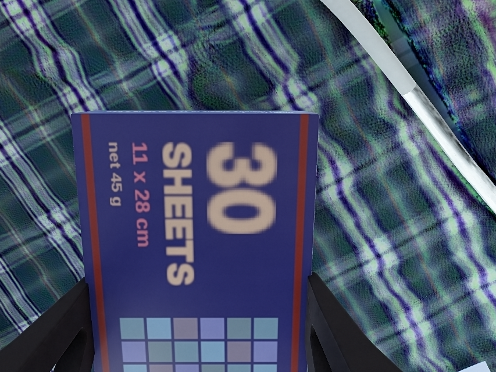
Input: How far does the hand have to reach forward to get level with the white cord? (in cm) Digits only.
Output: 4.8
Input: How much do the fingers need to go left or right to get in line with the white cord? (in cm) Digits only. Positive means right.
Output: +11.2
